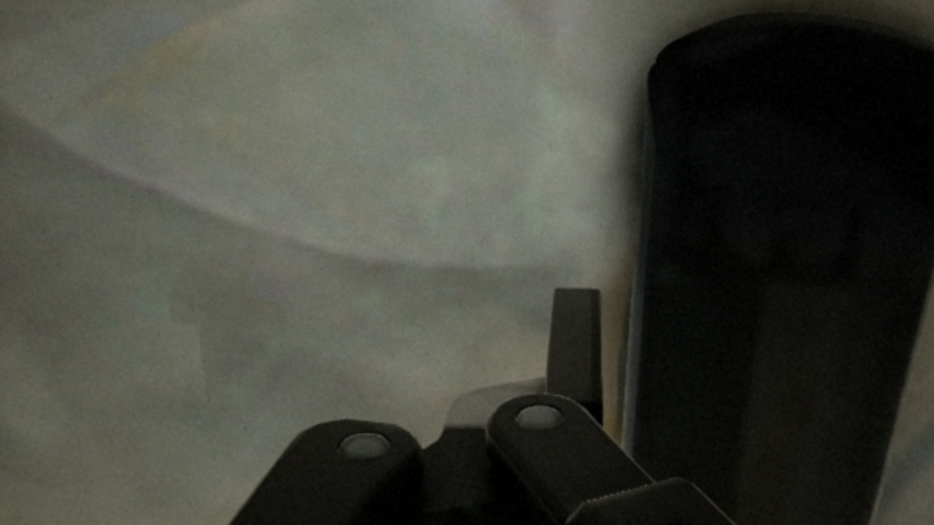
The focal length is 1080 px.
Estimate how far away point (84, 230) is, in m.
0.151
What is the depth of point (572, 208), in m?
0.165
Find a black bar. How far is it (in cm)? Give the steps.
Position in the image: (790, 401)
Opposite edges: (637, 253), (922, 325)
Size in the image = √((922 - 637)² + (325 - 253)²) = 294 px
Physical size ≈ 4.6 cm
Depth = focal length · physical size / size in the image = 1080 · 4.6 / 294 = 16.9 cm
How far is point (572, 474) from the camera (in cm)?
10.7
